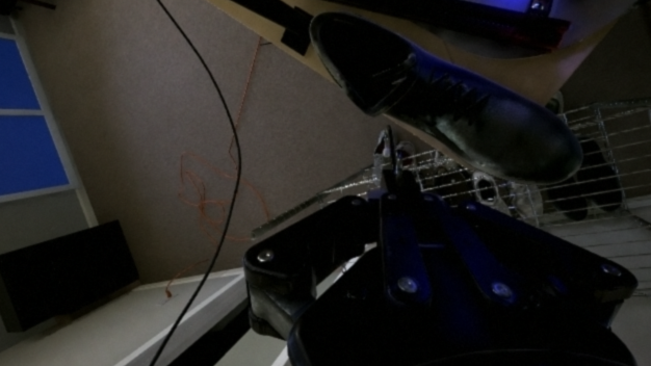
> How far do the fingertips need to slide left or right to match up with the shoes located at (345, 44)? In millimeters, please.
Left 38 millimeters.
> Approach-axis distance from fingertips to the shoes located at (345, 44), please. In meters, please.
Approximately 0.192 meters.
